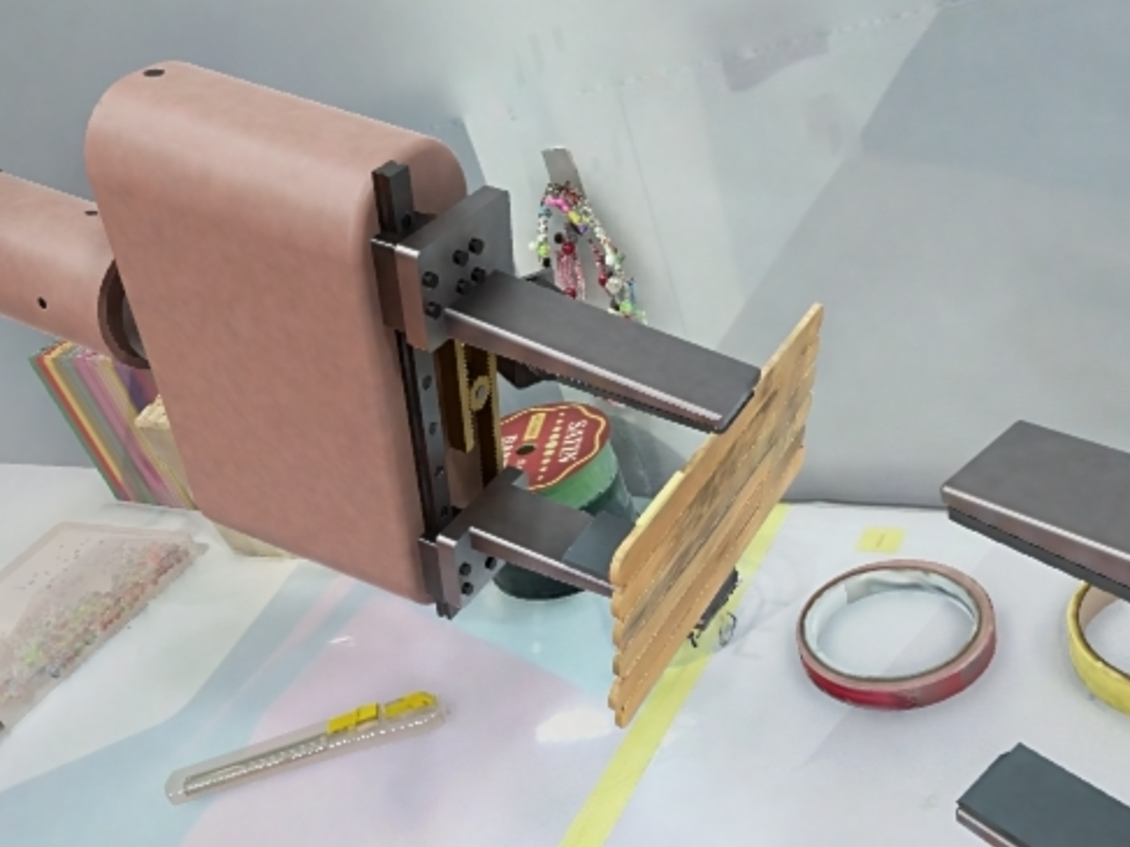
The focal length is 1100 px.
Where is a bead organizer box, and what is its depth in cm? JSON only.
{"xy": [17, 609], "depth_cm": 67.1}
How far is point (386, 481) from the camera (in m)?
0.295
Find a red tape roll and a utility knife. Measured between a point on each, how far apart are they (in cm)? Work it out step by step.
Red tape roll: pixel (913, 695), depth ≈ 44.3 cm
Utility knife: pixel (179, 790), depth ≈ 50.7 cm
Offset across the image ≈ 32.9 cm
Depth offset = 50.7 - 44.3 = 6.4 cm
Total distance = √(offset across the image² + depth offset²) = √(32.9² + 6.4²) = 33.5 cm
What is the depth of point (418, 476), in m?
0.301
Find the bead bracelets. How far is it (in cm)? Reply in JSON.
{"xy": [585, 210], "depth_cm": 51.2}
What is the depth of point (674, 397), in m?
0.246
